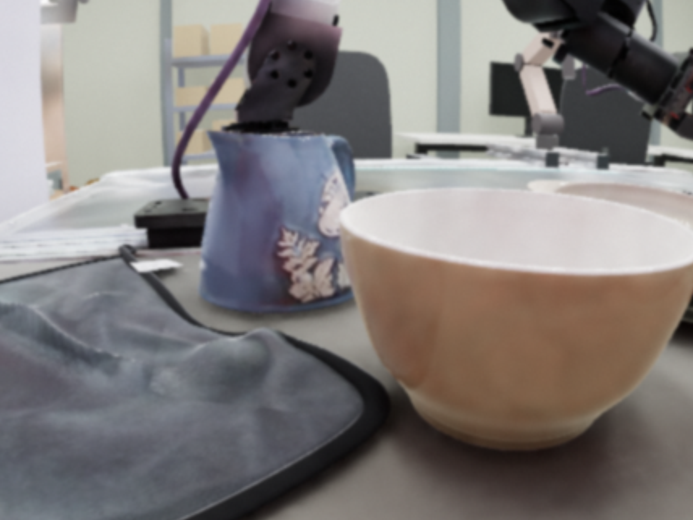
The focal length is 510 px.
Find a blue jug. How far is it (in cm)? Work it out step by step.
Pixel: (272, 188)
Edges: (275, 314), (278, 133)
Apparent size = sqrt((278 - 275)^2 + (314 - 133)^2) = 181 px
True size: about 9.0 cm
Depth = focal length * true size / apparent size = 510 * 9.0 / 181 = 25.4 cm
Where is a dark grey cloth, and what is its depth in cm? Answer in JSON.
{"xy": [17, 373], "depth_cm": 17.6}
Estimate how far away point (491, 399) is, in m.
0.124
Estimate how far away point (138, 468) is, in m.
0.129
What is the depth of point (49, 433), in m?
0.139
